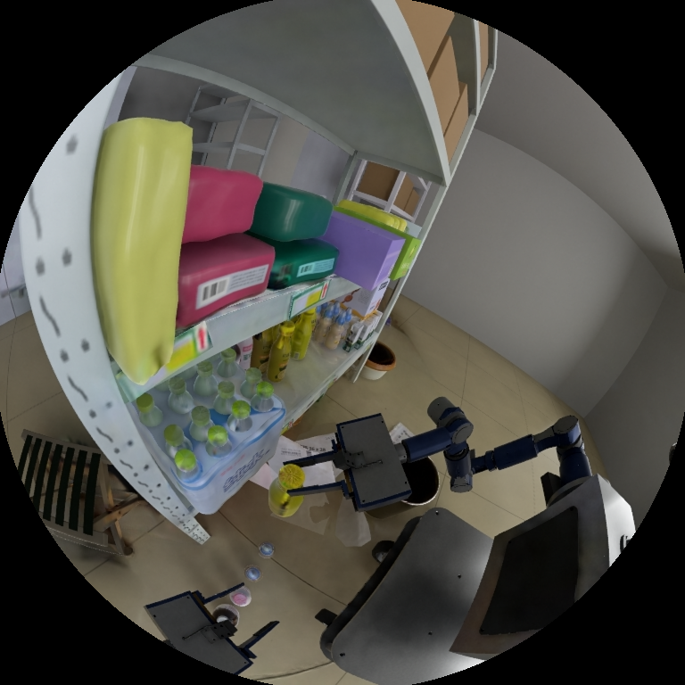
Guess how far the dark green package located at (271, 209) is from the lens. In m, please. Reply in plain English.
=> Its depth is about 0.23 m.
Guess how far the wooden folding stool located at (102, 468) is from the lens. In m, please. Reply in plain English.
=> Its depth is about 0.33 m.
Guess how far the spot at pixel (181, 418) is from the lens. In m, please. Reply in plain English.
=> Its depth is about 0.33 m.
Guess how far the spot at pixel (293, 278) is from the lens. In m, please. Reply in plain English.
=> Its depth is about 0.29 m.
